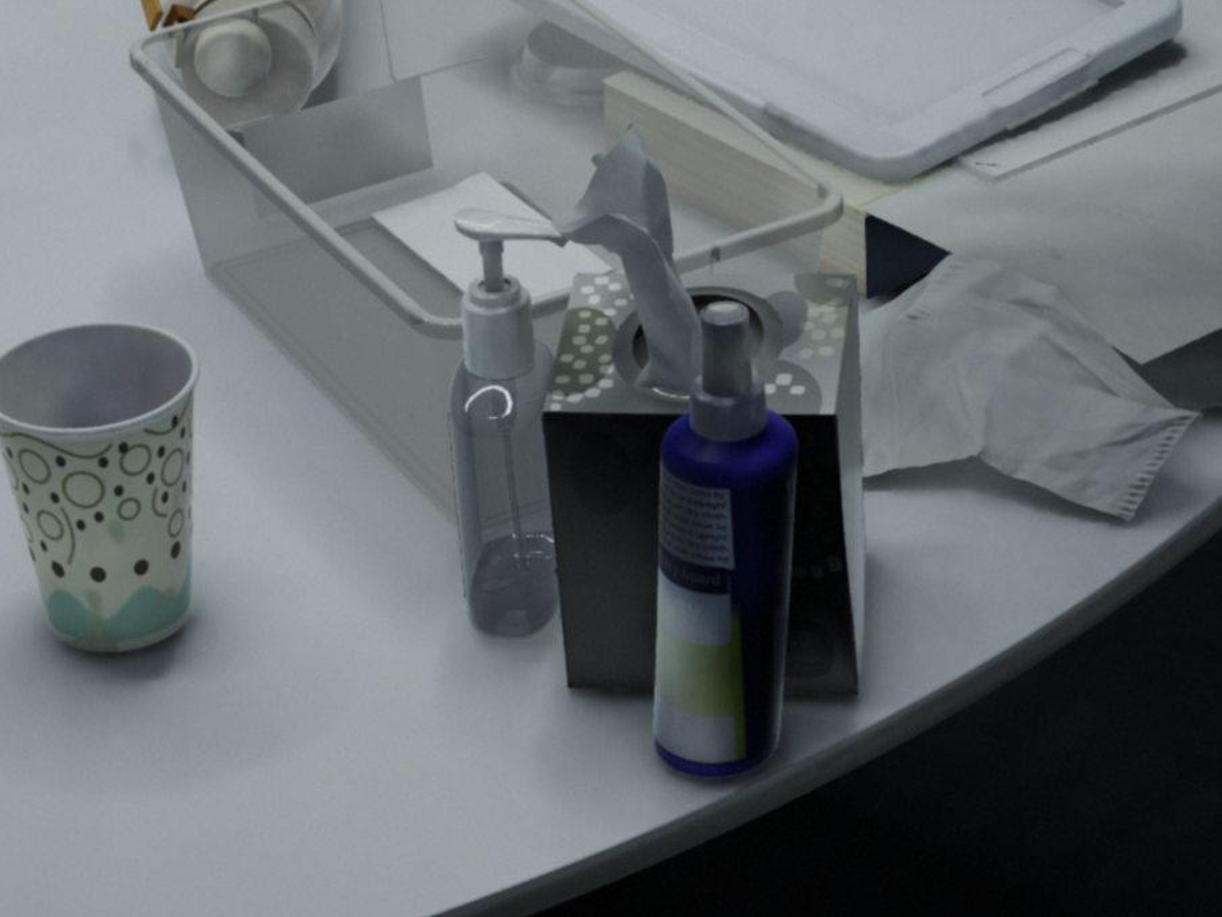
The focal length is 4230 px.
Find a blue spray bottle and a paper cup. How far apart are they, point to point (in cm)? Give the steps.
Blue spray bottle: at (735, 643), depth ≈ 157.9 cm
Paper cup: at (64, 405), depth ≈ 172.5 cm
Gap in the image plane ≈ 28.3 cm
Depth gap = 172.5 - 157.9 = 14.6 cm
Distance = sqrt(gap in the image plane^2 + depth gap^2) = sqrt(28.3^2 + 14.6^2) = 31.8 cm
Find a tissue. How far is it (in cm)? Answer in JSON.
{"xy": [625, 209], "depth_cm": 160.7}
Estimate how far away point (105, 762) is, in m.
1.645
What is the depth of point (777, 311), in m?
1.662
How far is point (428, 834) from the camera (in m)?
1.593
